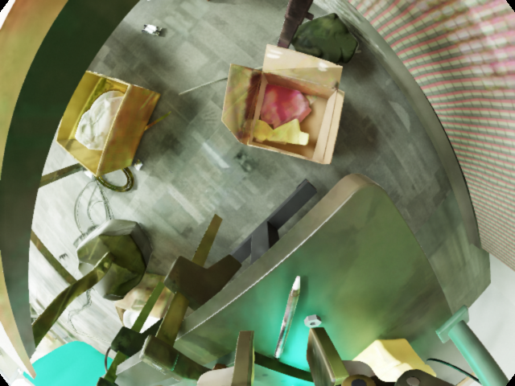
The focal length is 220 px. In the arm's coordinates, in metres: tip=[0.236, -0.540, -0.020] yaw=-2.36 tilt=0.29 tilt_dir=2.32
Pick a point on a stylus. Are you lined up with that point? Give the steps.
Stylus: at (289, 313)
Where the gripper would land: (276, 288)
Offset right in the picture ≈ 0.010 m
Offset up in the picture ≈ -0.018 m
Picture right, in the arm's axes = (cos(yaw), sin(yaw)) = (cos(-2.36), sin(-2.36)) = (-0.710, -0.704)
Picture up, in the arm's axes = (-sin(yaw), cos(yaw)) = (0.704, -0.710)
Move = offset right · picture right + offset up · picture up = 0.010 · (-0.710, -0.704) + (-0.018) · (0.704, -0.710) = (-0.020, 0.006) m
New position = tip + move = (0.236, -0.540) + (-0.020, 0.006) = (0.216, -0.534) m
Distance to move = √((-0.020)² + 0.006²) = 0.021 m
Lined up (within 0.02 m)? 0.021 ≥ 0.02, so no
